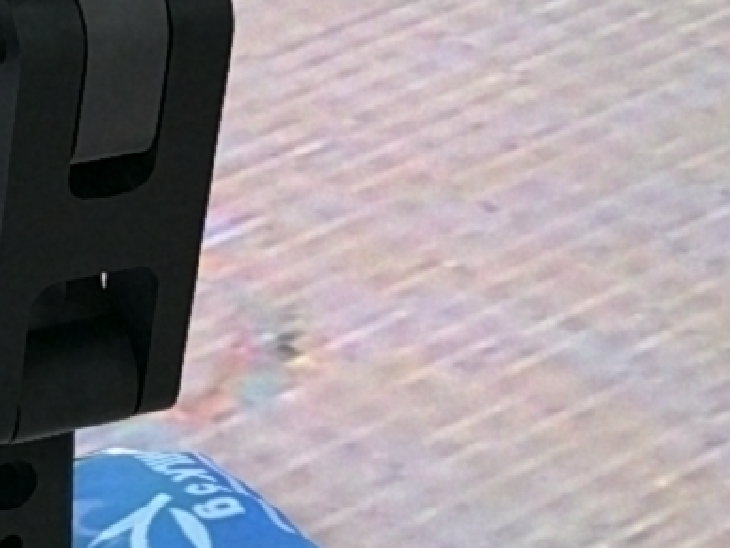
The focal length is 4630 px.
what is distance of the small blue packet at x=179, y=537 to the camera
Options: 0.376 metres | 0.689 metres | 1.263 metres
0.689 metres
Work out how far the surface at x=198, y=93 is from the camera's viewpoint.
Options: 0.116 metres | 0.057 metres | 0.480 metres | 0.236 metres
0.480 metres
quick q: the surface at x=488, y=257 under 2 metres from the cam?
Options: Yes | No
Yes
distance from camera to the surface at x=488, y=162?
Options: 0.829 metres | 0.372 metres | 1.237 metres | 0.555 metres
0.829 metres
How far from the camera would you say the surface at x=603, y=339 is?
Options: 0.770 metres | 0.168 metres | 0.360 metres
0.770 metres
What is the true 3D distance from the surface at x=70, y=234 to the small blue packet at x=179, y=537?
Options: 0.307 metres | 0.209 metres
0.209 metres
Depth difference? the surface at x=627, y=164 vs. the surface at x=70, y=234.
Options: 0.647 metres | 0.346 metres
0.346 metres
